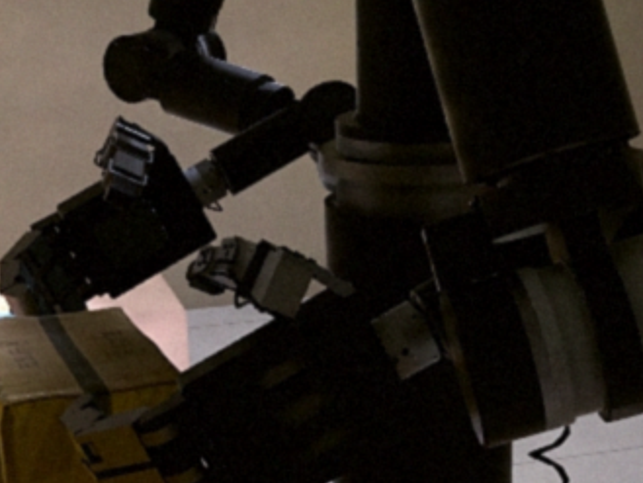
What distance separates the surface at (x=419, y=85) from the camera in cm? No need to be exact. Digits only.
Answer:
109
The surface at (x=368, y=309) is how far from the camera in cm? No need to be exact. Digits only.
Answer:
112
What's the depth of the surface at (x=282, y=331) in this frame in cm? No need to be exact. Digits only.
Answer:
86
